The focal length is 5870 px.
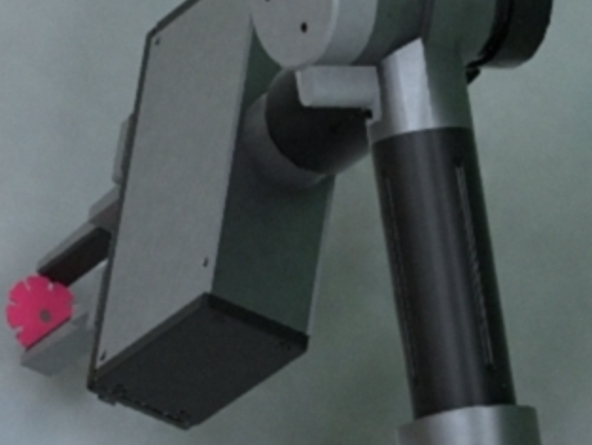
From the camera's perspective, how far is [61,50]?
2.283 metres

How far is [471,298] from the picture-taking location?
191.9 cm

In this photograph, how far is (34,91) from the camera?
2278 millimetres

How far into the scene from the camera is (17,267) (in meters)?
2.258

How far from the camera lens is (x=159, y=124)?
212.3 cm

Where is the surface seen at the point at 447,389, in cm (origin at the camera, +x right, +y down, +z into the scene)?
(4.9, 5.4, 191.3)

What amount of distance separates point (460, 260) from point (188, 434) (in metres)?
0.344

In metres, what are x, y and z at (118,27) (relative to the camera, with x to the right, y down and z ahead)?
(-0.069, -0.076, 2.286)

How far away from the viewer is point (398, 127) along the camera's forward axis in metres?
1.930

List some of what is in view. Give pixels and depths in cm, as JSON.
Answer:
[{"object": "pinkish red snowflake block", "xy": [25, 317], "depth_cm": 220.0}]

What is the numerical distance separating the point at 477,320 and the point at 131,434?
0.350 metres

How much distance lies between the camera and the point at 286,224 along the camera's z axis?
2.061 metres

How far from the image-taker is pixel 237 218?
2051 mm
